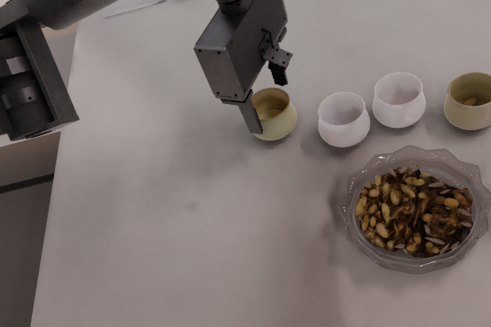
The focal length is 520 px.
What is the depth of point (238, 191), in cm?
78.5
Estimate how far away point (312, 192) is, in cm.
75.2
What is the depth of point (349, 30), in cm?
93.4
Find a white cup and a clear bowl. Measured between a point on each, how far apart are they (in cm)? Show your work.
White cup: pixel (398, 98), depth ~ 80.4 cm
Clear bowl: pixel (431, 160), depth ~ 69.8 cm
Offset across the image ~ 11.0 cm
Depth offset = 80.4 - 69.8 = 10.6 cm
Distance = sqrt(offset across the image**2 + depth offset**2) = sqrt(11.0**2 + 10.6**2) = 15.3 cm
